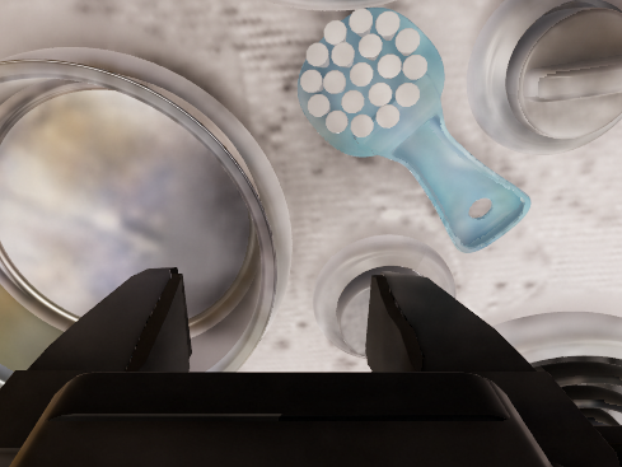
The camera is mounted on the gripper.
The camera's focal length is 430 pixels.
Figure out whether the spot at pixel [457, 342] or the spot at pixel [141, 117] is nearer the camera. the spot at pixel [457, 342]
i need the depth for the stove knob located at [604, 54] roughly 123 mm
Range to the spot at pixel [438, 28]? roughly 129 mm
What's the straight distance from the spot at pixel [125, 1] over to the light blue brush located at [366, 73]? roughly 75 mm
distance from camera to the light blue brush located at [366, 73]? roughly 108 mm
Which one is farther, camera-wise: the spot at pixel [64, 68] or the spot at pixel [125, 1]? the spot at pixel [125, 1]
